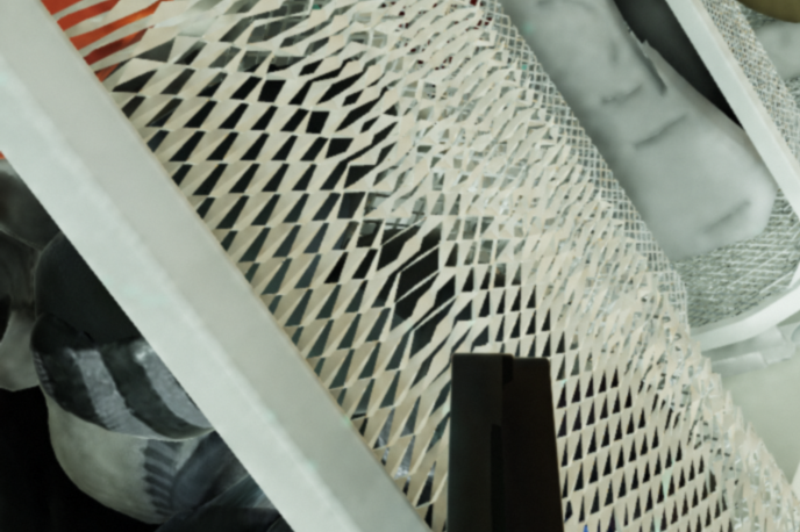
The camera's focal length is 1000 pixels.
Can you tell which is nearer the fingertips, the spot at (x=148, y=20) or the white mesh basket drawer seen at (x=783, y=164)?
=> The spot at (x=148, y=20)
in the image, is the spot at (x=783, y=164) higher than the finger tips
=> Yes
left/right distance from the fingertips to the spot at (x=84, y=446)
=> Left: 11.8 cm
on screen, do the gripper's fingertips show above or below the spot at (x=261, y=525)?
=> Above
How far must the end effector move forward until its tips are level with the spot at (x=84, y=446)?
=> Approx. 11.2 cm
